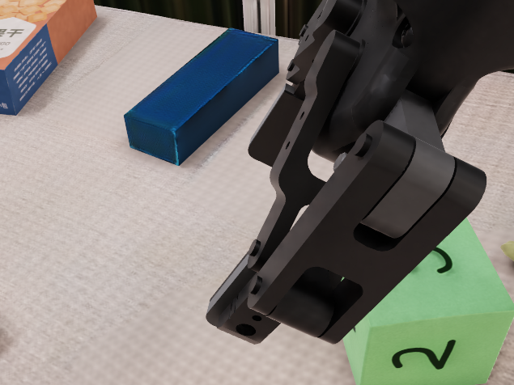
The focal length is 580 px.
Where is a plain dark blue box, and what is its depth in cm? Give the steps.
Location: (230, 75)
Edge pixels: (182, 66), (227, 121)
Size in pixels = √((227 − 182)² + (121 − 66)²) = 71 px
Real size ≈ 6.5 cm
Distance from the camera = focal length × real size ÷ size in pixels = 580 × 6.5 ÷ 71 = 53.1 cm
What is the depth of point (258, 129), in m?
0.254
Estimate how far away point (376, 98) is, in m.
0.135
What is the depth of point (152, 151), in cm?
49.3
